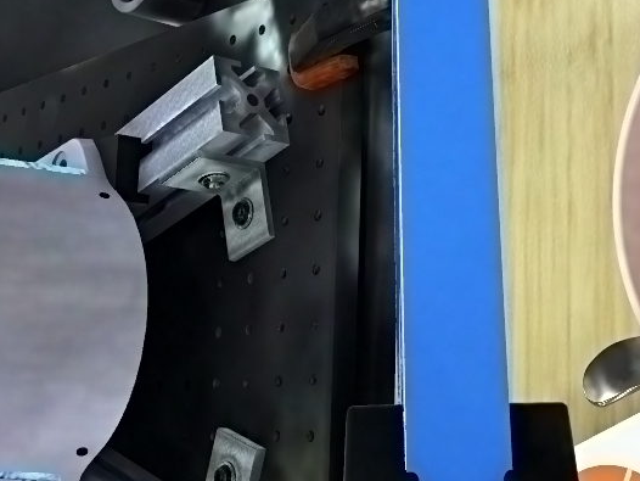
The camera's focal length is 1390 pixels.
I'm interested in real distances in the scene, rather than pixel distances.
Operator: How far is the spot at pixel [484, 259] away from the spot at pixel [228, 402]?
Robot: Measured in 3D, the distance from the spot at pixel [484, 259] to the spot at pixel [228, 402] is 55.0 cm.
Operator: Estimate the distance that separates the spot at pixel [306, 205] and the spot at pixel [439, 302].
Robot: The real-world distance between the spot at pixel [306, 205] and the spot at pixel [439, 302] is approximately 51.4 cm.
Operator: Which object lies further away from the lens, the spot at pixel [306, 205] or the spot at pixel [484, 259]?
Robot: In this photo, of the spot at pixel [306, 205] and the spot at pixel [484, 259], the more distant one is the spot at pixel [306, 205].
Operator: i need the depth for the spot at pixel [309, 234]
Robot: Relative to the camera, the spot at pixel [309, 234] sits at a depth of 64.8 cm.
